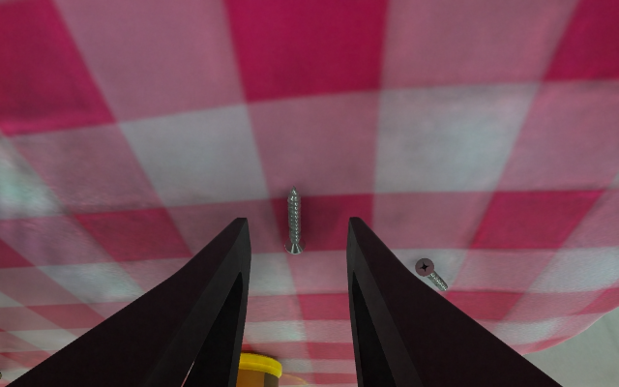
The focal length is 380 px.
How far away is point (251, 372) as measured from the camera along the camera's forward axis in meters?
0.215

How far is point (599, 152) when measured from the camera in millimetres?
93

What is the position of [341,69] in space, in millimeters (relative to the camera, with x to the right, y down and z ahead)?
(6, -25, 75)

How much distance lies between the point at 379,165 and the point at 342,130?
0.62 inches

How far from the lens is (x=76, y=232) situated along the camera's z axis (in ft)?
0.401

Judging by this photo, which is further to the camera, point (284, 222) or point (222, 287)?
point (284, 222)

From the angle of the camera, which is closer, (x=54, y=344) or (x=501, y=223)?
(x=501, y=223)

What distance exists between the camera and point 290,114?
84 millimetres

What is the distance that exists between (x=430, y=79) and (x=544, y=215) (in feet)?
0.212

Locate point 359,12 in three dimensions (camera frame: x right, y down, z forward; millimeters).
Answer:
(9, -32, 66)

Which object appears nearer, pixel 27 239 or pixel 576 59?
pixel 576 59

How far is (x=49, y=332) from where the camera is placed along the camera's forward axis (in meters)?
0.198

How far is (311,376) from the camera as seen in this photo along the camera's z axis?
265mm

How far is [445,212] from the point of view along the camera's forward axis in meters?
0.113

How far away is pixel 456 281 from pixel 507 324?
0.184ft

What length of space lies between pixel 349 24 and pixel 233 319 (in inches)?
2.74

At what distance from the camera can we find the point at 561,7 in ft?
0.216
